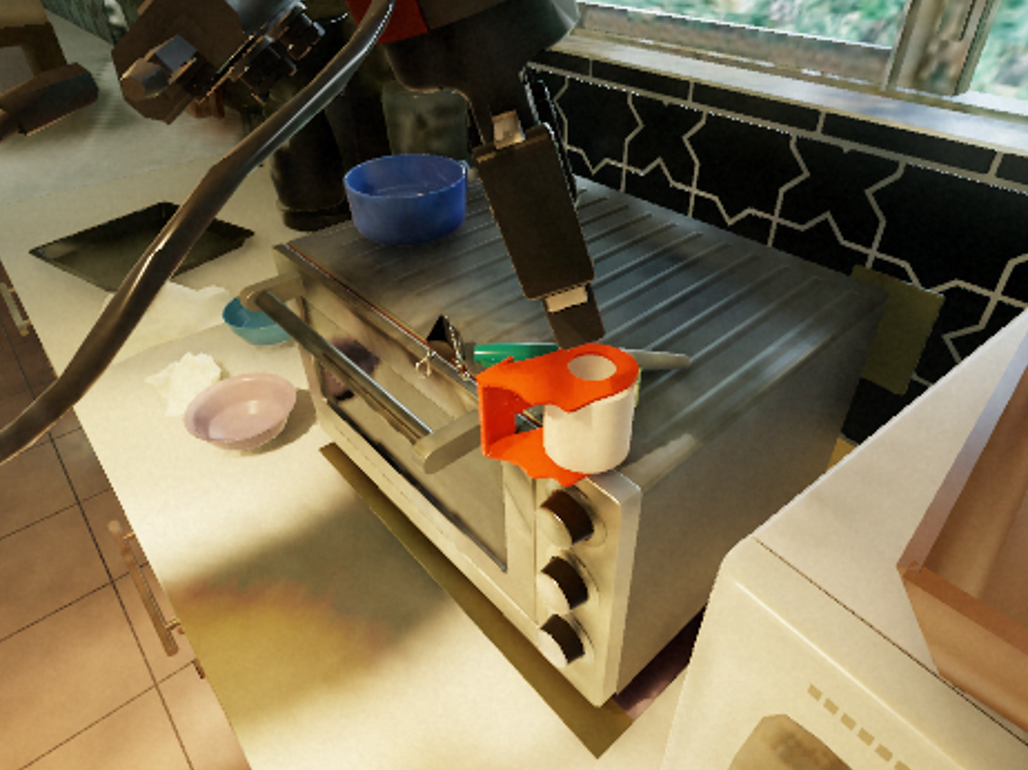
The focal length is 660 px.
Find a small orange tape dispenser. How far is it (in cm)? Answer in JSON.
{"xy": [590, 399], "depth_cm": 32.5}
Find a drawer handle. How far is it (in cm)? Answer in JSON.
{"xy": [159, 617], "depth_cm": 72.6}
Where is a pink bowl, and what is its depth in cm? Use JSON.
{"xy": [263, 401], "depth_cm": 78.2}
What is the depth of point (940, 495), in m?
0.204
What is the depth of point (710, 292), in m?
0.509
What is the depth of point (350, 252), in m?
0.572
